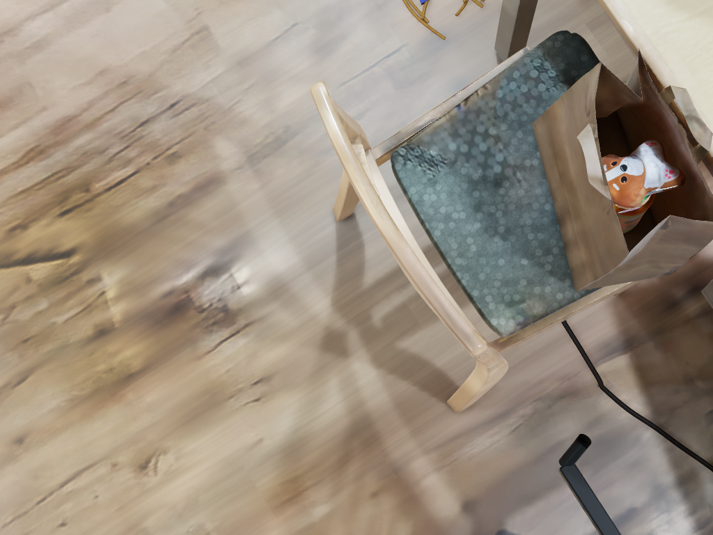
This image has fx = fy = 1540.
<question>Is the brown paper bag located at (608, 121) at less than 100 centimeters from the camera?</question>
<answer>No</answer>
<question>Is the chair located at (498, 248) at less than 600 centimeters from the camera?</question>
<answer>Yes</answer>
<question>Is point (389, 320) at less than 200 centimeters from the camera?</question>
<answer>No</answer>
